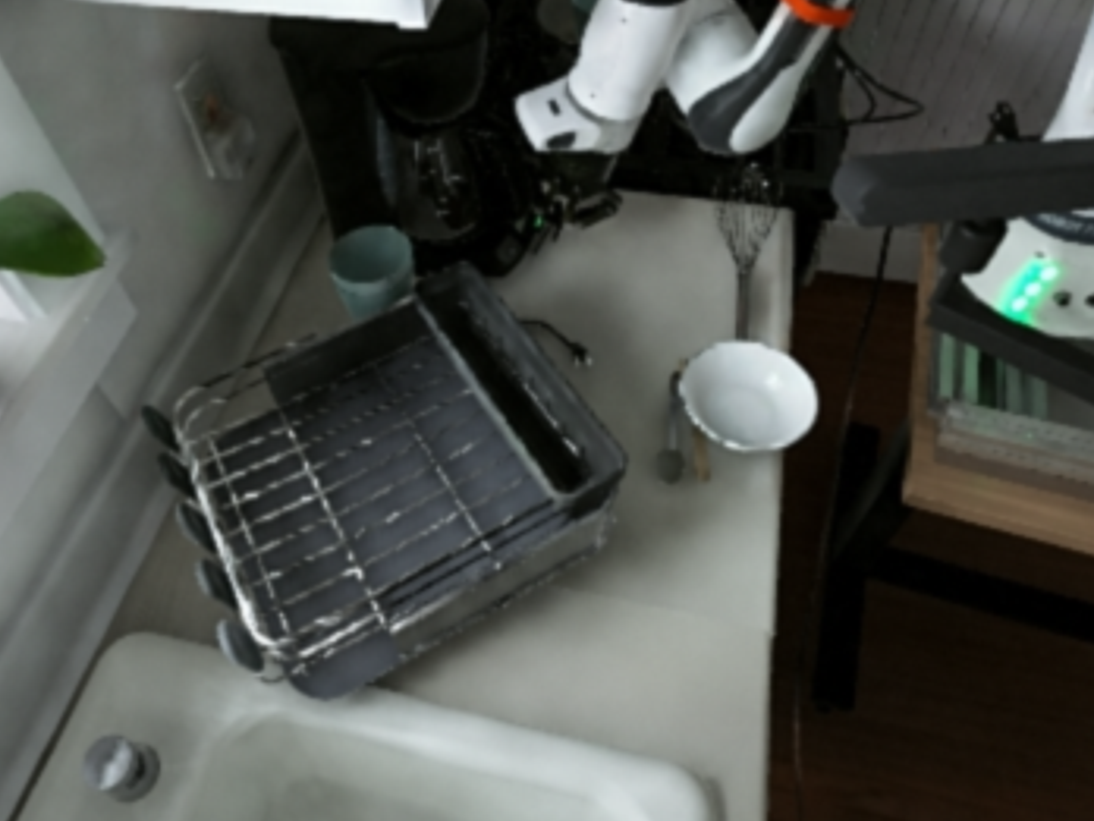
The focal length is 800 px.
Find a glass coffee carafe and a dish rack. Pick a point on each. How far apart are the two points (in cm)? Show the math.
Glass coffee carafe: pixel (429, 190), depth ≈ 94.0 cm
Dish rack: pixel (438, 498), depth ≈ 78.9 cm
Offset across the image ≈ 33.5 cm
Depth offset = 94.0 - 78.9 = 15.1 cm
Straight-line distance = √(offset across the image² + depth offset²) = √(33.5² + 15.1²) = 36.7 cm
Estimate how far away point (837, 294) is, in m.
2.13
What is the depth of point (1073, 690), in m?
1.50
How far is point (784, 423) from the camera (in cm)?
84.0
